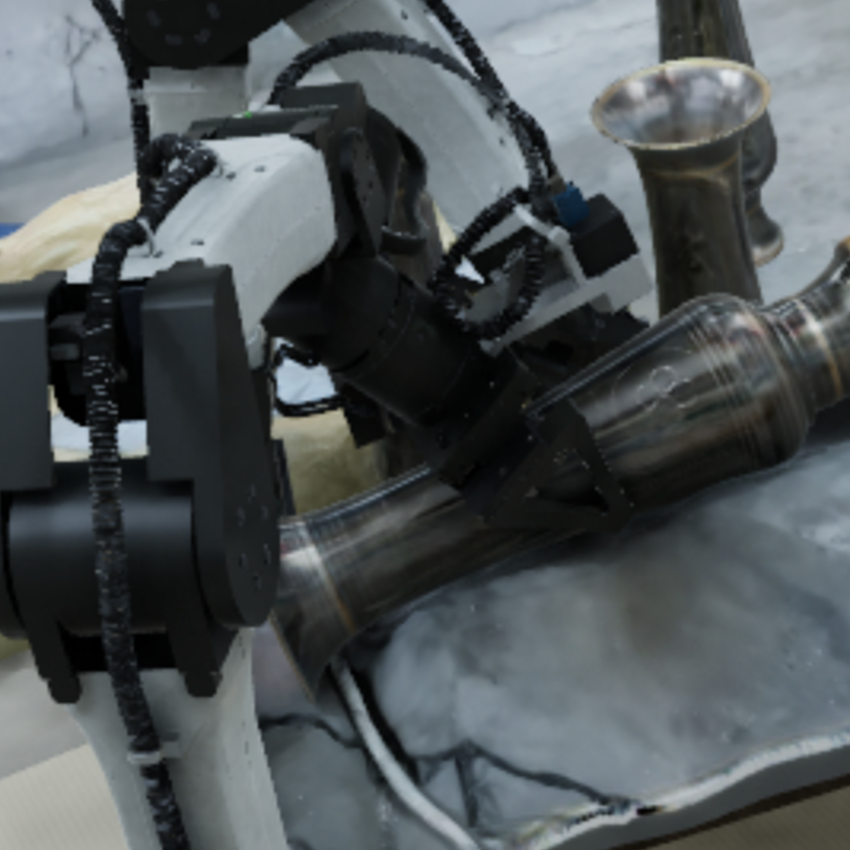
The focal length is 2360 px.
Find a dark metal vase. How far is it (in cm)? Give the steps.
Pixel: (730, 421)
Opposite edges: (686, 302), (767, 467)
Span in pixels = sqrt((767 - 686)^2 + (467 - 302)^2) = 184 px
True span ≈ 9.0 cm
Depth = focal length * true span / span in pixels = 2360 * 9.0 / 184 = 115.4 cm
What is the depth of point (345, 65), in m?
1.247
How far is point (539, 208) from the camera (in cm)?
109.4
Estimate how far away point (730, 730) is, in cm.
109.1
